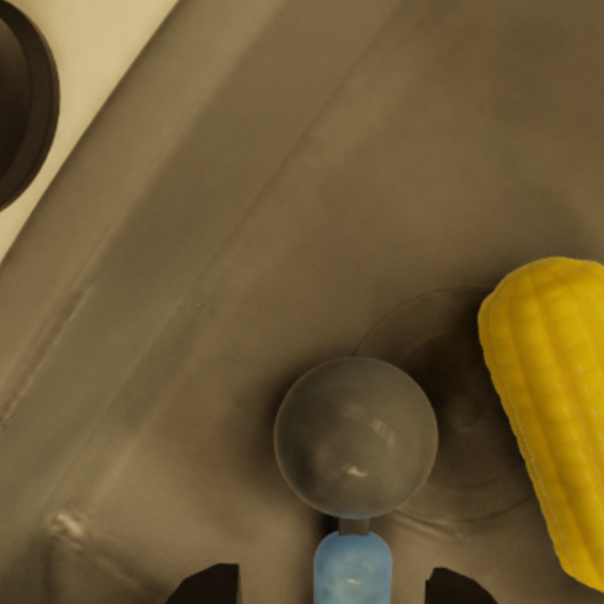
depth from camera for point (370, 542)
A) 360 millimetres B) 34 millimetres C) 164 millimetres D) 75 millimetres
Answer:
C
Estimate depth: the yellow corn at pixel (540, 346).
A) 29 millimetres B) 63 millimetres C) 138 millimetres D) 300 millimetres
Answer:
C
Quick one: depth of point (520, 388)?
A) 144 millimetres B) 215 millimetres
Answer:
A
